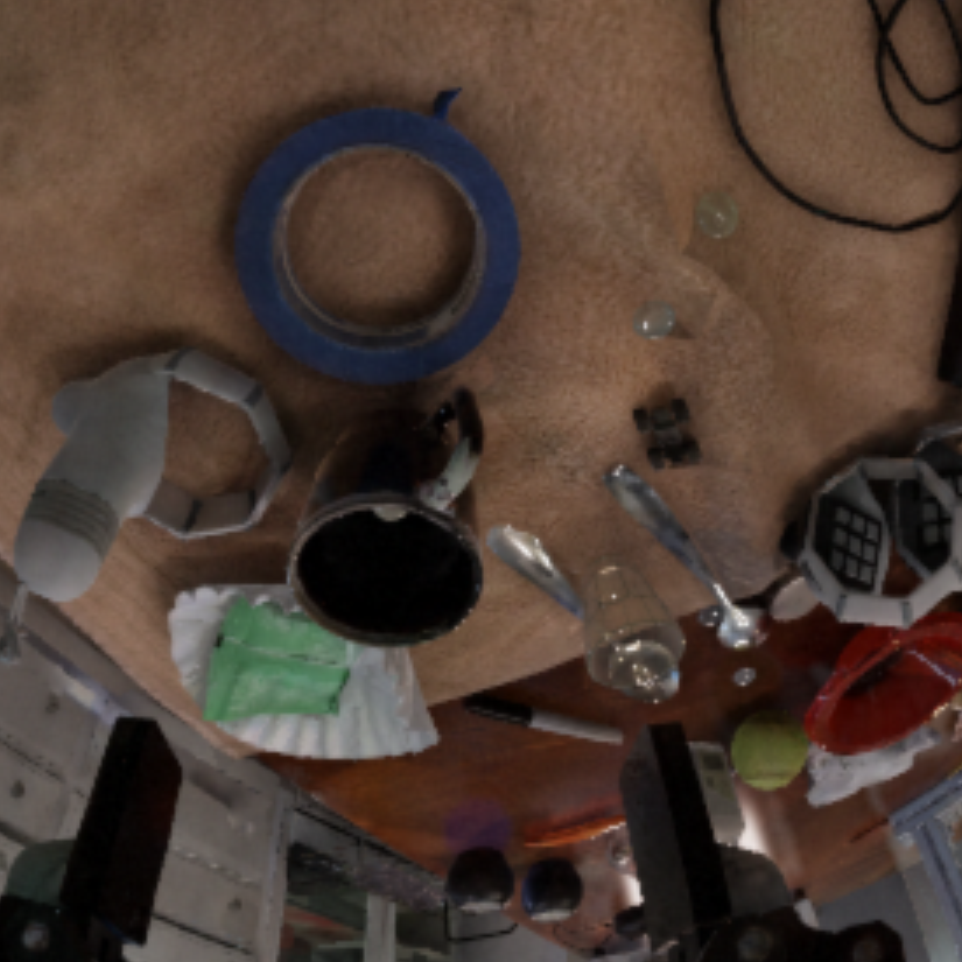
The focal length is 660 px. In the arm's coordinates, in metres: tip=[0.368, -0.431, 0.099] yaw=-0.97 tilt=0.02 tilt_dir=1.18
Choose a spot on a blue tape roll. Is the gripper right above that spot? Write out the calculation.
Blue tape roll: at (414, 344)
Going straight down, the gripper lands at: (409, 347)
Offset right in the image ≈ 0.003 m
Offset up in the image ≈ 0.002 m
Image right, in the arm's axes = (cos(yaw), sin(yaw)) = (cos(-0.97), sin(-0.97)) = (0.565, -0.825)
Image up, in the arm's axes = (-sin(yaw), cos(yaw)) = (0.825, 0.565)
Move = offset right × image right + offset up × image up = 0.003 × (0.565, -0.825) + 0.002 × (0.825, 0.565) = (0.003, -0.001) m
New position = tip + move = (0.368, -0.431) + (0.003, -0.001) = (0.371, -0.432) m
Length of the move = √(0.003² + (-0.001)²) = 0.003 m
Lined up (within 0.02 m)? 0.003 < 0.02, so yes
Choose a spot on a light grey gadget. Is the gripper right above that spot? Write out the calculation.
Light grey gadget: at (106, 494)
Going straight down, the gripper lands at: (409, 347)
Offset right in the image ≈ -0.110 m
Offset up in the image ≈ -0.029 m
Image right, in the arm's axes = (cos(yaw), sin(yaw)) = (cos(-0.97), sin(-0.97)) = (0.565, -0.825)
Image up, in the arm's axes = (-sin(yaw), cos(yaw)) = (0.825, 0.565)
Move = offset right × image right + offset up × image up = -0.110 × (0.565, -0.825) + (-0.029) × (0.825, 0.565) = (-0.086, 0.074) m
New position = tip + move = (0.368, -0.431) + (-0.086, 0.074) = (0.282, -0.357) m
Length of the move = √((-0.086)² + 0.074²) = 0.113 m
Lined up (within 0.02 m)? 0.113 ≥ 0.02, so no
